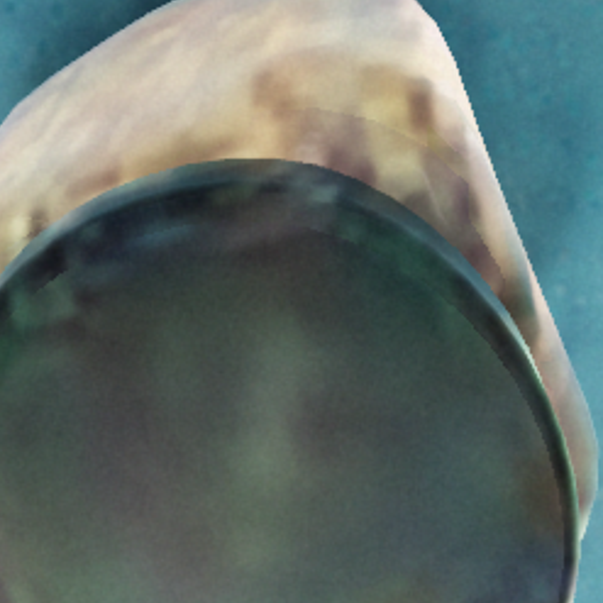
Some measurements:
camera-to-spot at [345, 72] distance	15.9 cm
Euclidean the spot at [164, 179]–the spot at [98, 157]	1.7 cm
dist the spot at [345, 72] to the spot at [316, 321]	3.3 cm
